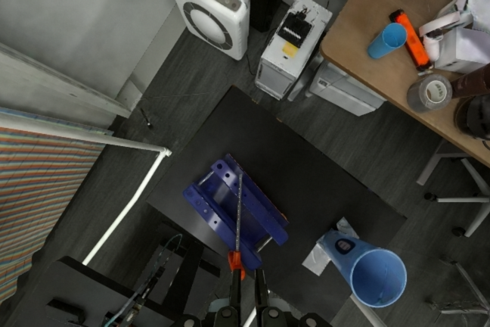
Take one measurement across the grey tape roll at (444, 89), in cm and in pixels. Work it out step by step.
True span ≈ 11.3 cm
Opposite edges: (425, 77), (433, 110)
Apparent span = √((433 − 425)² + (110 − 77)²) = 34 px
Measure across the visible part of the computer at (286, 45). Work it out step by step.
True span ≈ 21.9 cm
Opposite edges: (272, 37), (309, 58)
Apparent span = √((309 − 272)² + (58 − 37)²) = 43 px
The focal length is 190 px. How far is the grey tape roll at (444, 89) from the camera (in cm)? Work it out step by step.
Distance = focal length × true span ÷ apparent span = 190 × 11.3 ÷ 34 = 63.1 cm
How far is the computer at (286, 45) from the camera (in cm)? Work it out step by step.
Distance = focal length × true span ÷ apparent span = 190 × 21.9 ÷ 43 = 96.8 cm
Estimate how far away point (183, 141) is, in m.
1.375
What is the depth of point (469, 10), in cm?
61.0
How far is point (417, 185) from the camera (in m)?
1.441
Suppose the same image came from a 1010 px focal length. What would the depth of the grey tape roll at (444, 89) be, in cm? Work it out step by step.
Distance = focal length × true span ÷ apparent span = 1010 × 11.3 ÷ 34 = 335.7 cm
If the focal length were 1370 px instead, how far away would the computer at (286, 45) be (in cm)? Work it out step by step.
Distance = focal length × true span ÷ apparent span = 1370 × 21.9 ÷ 43 = 697.7 cm
